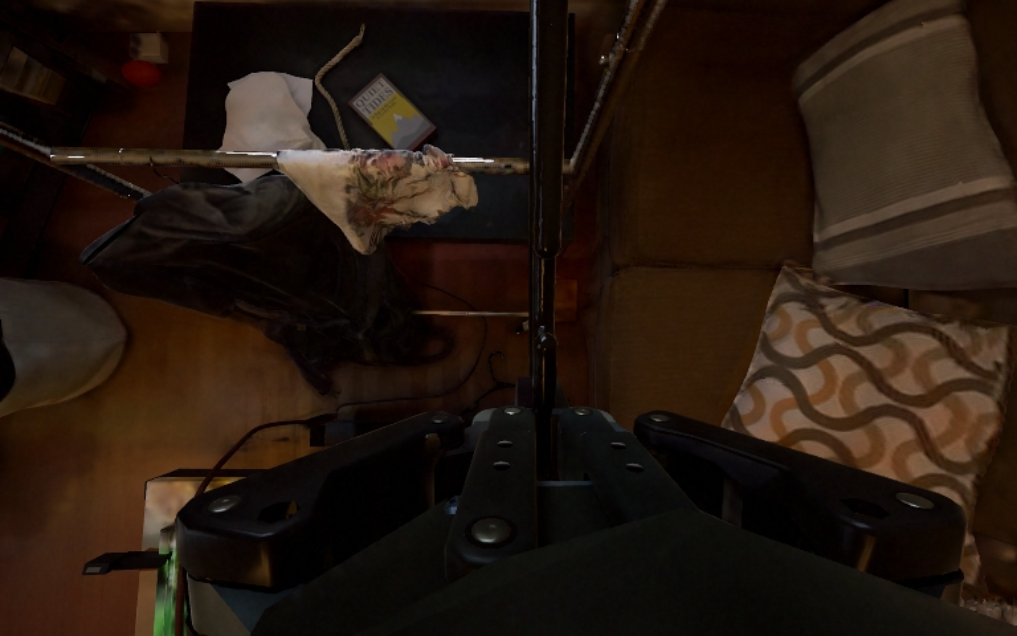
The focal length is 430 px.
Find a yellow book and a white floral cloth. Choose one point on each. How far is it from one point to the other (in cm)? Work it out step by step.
Yellow book: at (375, 113), depth ≈ 97.6 cm
White floral cloth: at (403, 192), depth ≈ 63.2 cm
Offset across the image ≈ 31.7 cm
Depth offset = 97.6 − 63.2 = 34.4 cm
Straight-line distance = √(offset across the image² + depth offset²) = √(31.7² + 34.4²) = 46.8 cm
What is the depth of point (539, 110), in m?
0.101
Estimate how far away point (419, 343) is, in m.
1.396
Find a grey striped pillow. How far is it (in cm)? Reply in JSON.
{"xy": [895, 179], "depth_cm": 82.8}
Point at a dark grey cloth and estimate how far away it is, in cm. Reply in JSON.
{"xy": [219, 261], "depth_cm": 80.6}
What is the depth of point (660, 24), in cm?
101.7
